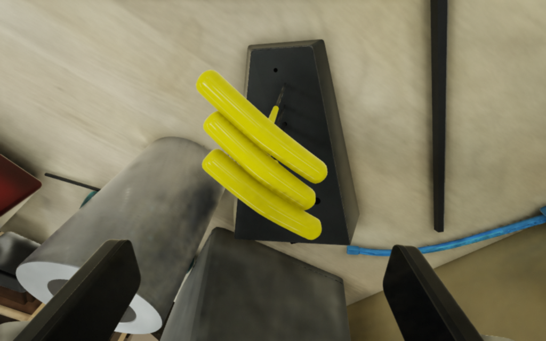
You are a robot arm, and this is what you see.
What's the offset between my fingertips and the spot at (519, 315), per axis of my own frame? I need it in centimetres.
Answer: Approximately 24.3 centimetres to the right, 16.4 centimetres down and 7.6 centimetres forward.
What's the offset between my fingertips and the spot at (182, 59), per axis of my own frame? I need it in centimetres.
Answer: Approximately 7.4 centimetres to the left, 6.1 centimetres up and 15.6 centimetres forward.
What's the offset between my fingertips and the spot at (133, 84), per axis of my own frame? I need it in centimetres.
Answer: Approximately 12.9 centimetres to the left, 3.9 centimetres up and 16.9 centimetres forward.
